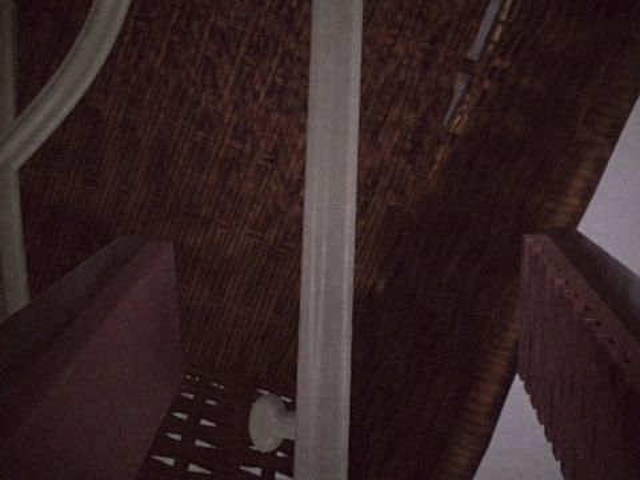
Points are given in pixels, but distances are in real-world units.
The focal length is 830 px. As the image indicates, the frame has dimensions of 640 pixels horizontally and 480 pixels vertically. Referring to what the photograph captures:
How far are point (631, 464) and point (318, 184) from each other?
3.85 inches

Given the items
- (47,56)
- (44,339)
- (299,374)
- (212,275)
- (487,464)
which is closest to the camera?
(44,339)

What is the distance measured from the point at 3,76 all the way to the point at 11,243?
0.130 ft

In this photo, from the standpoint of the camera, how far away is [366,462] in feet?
0.767

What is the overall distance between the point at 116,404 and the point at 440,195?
7.50 inches

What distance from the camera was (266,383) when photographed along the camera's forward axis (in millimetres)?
296

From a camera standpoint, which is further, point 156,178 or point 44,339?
point 156,178

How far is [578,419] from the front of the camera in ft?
0.259

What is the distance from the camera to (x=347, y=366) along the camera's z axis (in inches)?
5.90

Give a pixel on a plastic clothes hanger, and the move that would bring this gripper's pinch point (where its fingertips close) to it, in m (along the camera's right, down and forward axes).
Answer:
[323,259], offset (-0.003, -0.005, 0.042)

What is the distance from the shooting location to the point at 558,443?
88mm

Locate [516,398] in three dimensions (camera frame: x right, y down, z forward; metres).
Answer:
(0.075, 0.061, 0.316)

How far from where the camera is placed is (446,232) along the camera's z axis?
243 millimetres

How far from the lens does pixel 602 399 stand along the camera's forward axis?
7.1 cm

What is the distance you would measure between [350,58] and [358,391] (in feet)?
0.466

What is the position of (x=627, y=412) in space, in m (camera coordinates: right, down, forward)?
(0.024, 0.014, 0.065)

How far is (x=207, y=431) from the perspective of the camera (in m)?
0.252

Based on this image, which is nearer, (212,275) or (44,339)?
(44,339)
